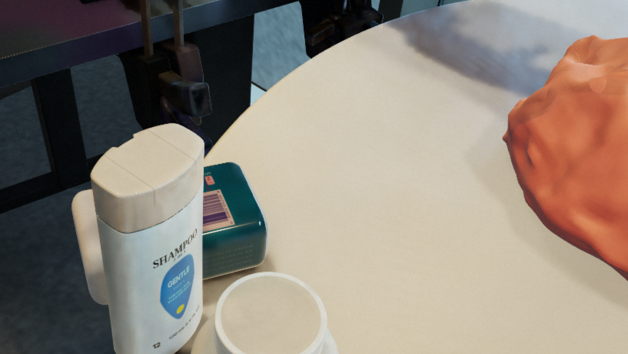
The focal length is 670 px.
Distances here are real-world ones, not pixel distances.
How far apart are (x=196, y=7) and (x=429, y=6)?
3.597 feet

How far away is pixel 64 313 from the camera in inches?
60.99

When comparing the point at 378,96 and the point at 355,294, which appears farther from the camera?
the point at 378,96

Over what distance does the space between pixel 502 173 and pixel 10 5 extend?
16.44 inches

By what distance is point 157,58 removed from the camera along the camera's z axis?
0.557 meters

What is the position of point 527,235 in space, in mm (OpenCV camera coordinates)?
(130, 36, 409)

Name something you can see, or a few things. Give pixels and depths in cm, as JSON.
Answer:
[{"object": "white bottle", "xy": [134, 271], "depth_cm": 26.2}]

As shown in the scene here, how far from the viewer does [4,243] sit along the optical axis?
66.15 inches

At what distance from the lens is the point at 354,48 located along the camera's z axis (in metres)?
0.543

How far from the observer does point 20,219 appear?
5.714 feet

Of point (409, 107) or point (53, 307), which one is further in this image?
point (53, 307)

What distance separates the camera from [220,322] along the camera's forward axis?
0.742ft

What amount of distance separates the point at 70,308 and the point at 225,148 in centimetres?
128.1

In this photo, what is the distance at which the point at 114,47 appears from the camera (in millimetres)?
551

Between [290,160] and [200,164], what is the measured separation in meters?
0.179

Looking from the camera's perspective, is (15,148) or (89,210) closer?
(89,210)

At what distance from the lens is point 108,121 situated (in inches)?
81.16

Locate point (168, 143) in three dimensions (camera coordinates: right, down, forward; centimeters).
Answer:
(-5.6, -1.3, 25.6)
